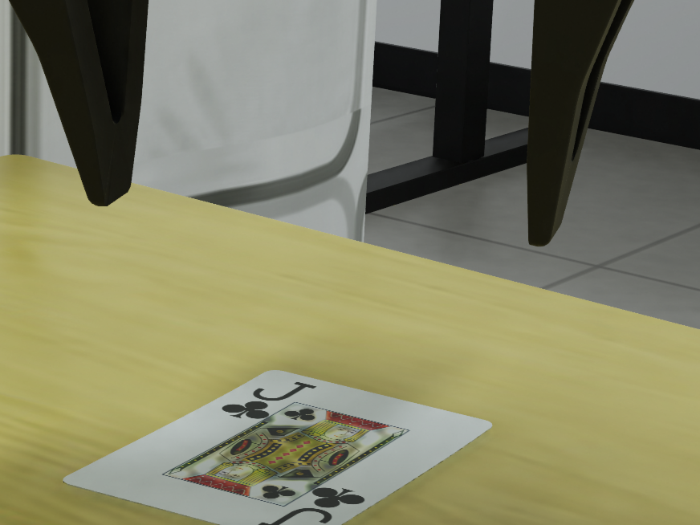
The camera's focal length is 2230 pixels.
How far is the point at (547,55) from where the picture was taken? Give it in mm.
roughly 367 mm
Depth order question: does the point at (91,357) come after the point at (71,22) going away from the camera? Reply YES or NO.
YES
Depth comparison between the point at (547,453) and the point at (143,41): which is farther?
the point at (547,453)
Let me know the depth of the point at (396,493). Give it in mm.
roughly 490 mm
